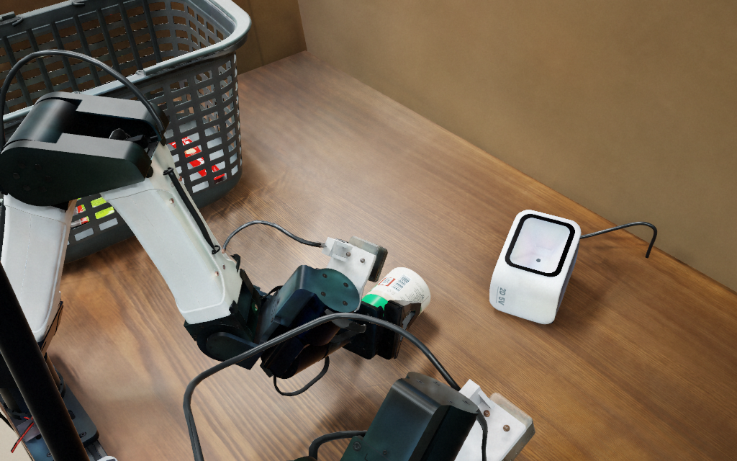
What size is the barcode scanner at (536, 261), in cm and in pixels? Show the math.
Actual span ≈ 14.0 cm
Edges: (518, 316), (552, 215)
Apparent span = √((552 - 518)² + (316 - 215)²) = 107 px
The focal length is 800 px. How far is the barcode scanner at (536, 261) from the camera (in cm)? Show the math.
Distance from the camera = focal length · actual span / apparent span = 800 · 14.0 / 107 = 104.7 cm
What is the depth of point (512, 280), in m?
1.011
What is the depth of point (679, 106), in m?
0.982
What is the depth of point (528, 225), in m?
1.055
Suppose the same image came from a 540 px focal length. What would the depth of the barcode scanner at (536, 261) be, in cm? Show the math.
Distance from the camera = focal length · actual span / apparent span = 540 · 14.0 / 107 = 70.7 cm
